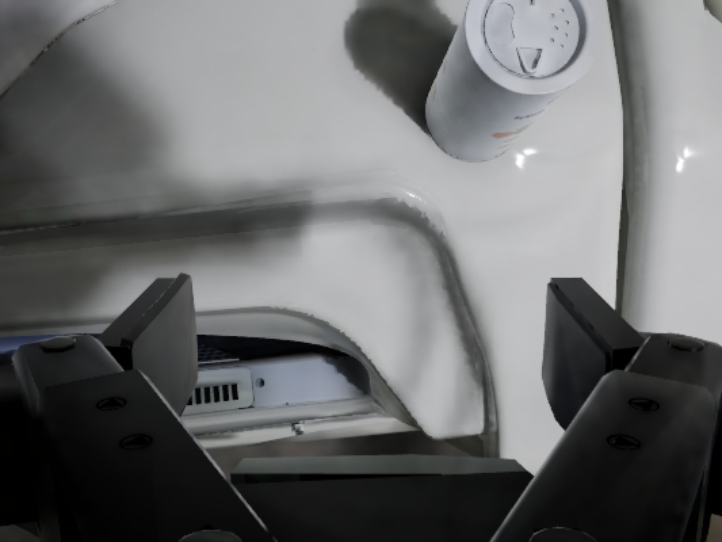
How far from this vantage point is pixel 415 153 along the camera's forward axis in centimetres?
31.4

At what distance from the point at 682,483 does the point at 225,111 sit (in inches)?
10.72

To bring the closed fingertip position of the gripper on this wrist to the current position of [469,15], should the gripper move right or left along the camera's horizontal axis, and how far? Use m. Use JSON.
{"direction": "right", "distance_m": 0.030}

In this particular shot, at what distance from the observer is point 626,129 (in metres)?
0.33

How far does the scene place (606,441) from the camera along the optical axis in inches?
2.76

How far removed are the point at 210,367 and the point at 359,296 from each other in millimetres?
436

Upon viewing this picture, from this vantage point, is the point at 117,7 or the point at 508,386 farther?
the point at 508,386

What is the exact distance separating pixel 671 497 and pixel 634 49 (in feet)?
0.98

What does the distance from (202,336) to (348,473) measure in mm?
894

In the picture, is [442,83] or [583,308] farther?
[442,83]

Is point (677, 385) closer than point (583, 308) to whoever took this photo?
Yes

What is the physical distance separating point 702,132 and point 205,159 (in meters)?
0.20

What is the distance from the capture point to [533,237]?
0.33 m

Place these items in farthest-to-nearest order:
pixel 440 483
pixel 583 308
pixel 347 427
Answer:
pixel 347 427
pixel 583 308
pixel 440 483

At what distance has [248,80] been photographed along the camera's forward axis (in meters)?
0.32

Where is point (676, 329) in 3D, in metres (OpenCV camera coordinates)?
(0.138, 0.026, 0.342)

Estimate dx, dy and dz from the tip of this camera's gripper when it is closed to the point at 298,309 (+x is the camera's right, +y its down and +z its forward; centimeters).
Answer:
(-3.0, 0.8, 19.6)

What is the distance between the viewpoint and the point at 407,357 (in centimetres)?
36.3

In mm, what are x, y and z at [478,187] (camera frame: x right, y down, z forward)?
(48, -34, 319)

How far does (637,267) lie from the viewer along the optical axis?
1.105 ft

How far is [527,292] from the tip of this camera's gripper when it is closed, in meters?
0.19

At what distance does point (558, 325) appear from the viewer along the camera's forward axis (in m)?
0.14

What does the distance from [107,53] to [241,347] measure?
2.095 feet

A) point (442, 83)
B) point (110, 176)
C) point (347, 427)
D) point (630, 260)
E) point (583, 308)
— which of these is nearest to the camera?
point (583, 308)

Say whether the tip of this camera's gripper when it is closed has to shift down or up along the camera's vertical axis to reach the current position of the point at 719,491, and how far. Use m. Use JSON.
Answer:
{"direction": "down", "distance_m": 0.019}

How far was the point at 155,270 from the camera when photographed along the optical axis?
0.34 m

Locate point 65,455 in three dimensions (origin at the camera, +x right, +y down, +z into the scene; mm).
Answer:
(-27, 17, 70)
